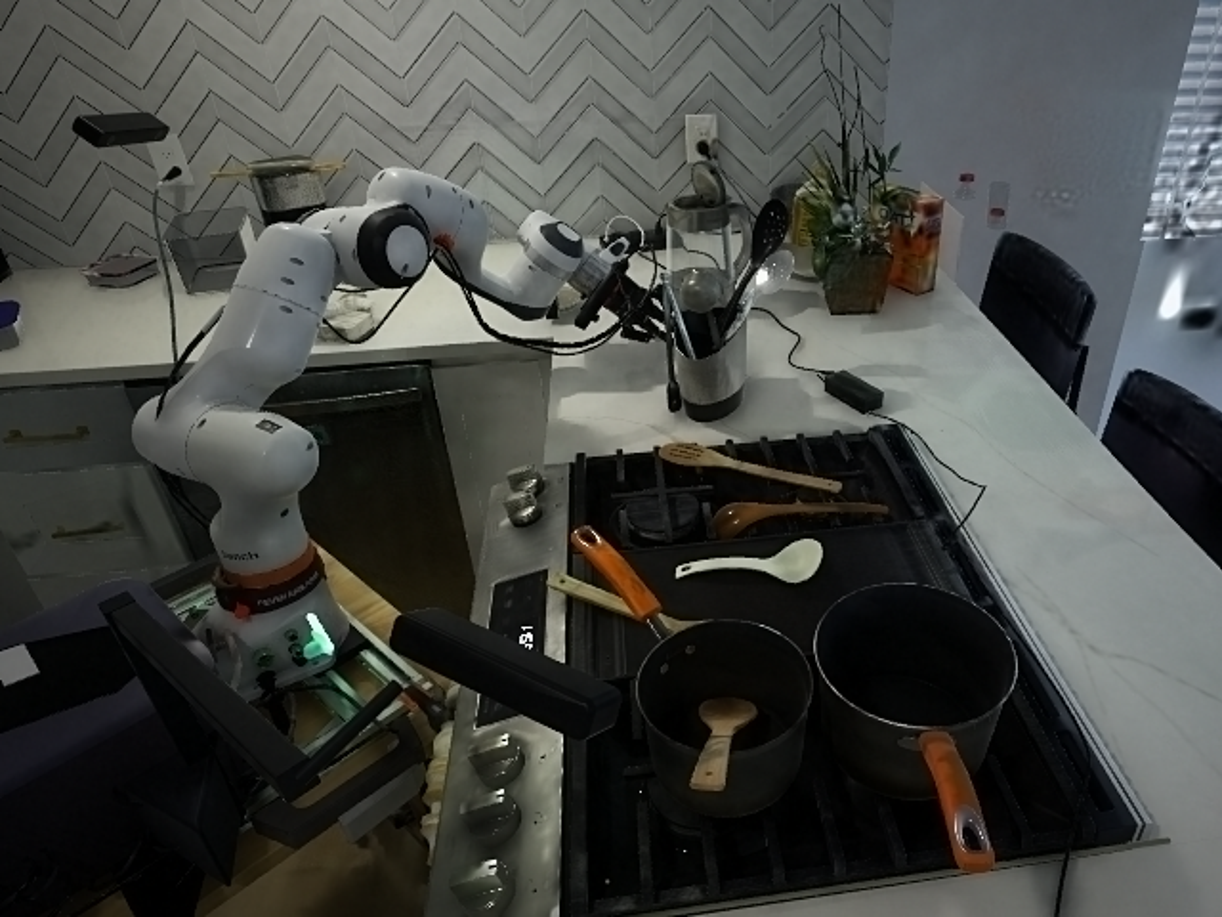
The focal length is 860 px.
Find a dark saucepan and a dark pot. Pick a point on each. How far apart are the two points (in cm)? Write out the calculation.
Dark saucepan: at (764, 751), depth ≈ 76.8 cm
Dark pot: at (879, 654), depth ≈ 95.0 cm
Offset in the image plane ≈ 14.1 cm
Depth offset = 95.0 − 76.8 = 18.2 cm
Distance = √(offset in the image plane² + depth offset²) = √(14.1² + 18.2²) = 23.0 cm
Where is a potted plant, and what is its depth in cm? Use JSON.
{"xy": [867, 268], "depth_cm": 182.1}
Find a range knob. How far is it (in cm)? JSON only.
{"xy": [489, 755], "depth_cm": 89.5}
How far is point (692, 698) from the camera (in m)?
0.93
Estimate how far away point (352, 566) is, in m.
2.08
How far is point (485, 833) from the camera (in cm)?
83.4
